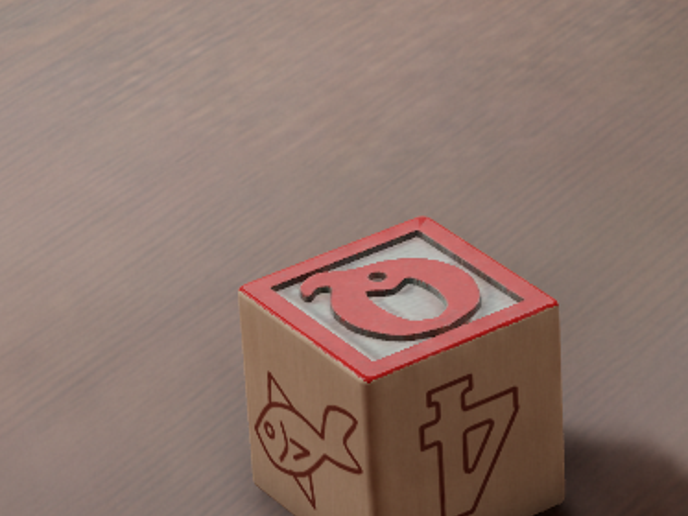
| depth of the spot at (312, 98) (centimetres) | 58 |
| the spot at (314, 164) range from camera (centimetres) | 56 |
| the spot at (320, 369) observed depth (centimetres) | 46 |
